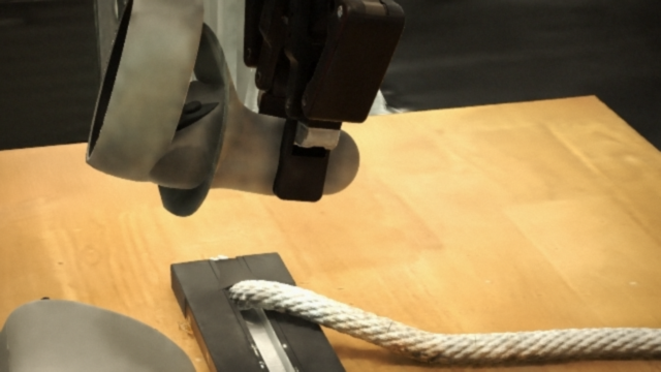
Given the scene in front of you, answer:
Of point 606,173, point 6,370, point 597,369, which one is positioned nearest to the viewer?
point 6,370

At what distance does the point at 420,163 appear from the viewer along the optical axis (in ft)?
4.93

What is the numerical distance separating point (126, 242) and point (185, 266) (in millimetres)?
91

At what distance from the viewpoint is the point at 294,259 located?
133.7 centimetres

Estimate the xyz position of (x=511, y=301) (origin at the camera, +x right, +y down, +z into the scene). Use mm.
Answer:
(110, 70, 1270)

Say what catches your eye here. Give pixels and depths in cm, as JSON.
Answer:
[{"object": "hand controller", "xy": [198, 119], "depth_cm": 90.2}, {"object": "white rope", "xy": [600, 346], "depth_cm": 118.5}]

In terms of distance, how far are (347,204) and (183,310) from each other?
8.17 inches

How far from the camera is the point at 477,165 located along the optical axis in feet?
4.91

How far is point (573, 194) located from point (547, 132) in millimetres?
131

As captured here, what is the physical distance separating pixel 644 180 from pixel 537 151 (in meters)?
0.09

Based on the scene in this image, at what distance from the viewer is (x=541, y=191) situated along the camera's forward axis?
1.45m

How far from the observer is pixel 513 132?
1.56 metres

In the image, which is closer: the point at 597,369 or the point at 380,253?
the point at 597,369

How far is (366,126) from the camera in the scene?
158.1cm

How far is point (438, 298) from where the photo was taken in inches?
50.26

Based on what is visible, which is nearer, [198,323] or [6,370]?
[6,370]

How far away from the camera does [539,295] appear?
1.28 meters

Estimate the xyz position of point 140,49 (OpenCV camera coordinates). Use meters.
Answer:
(-0.080, -0.058, 0.884)
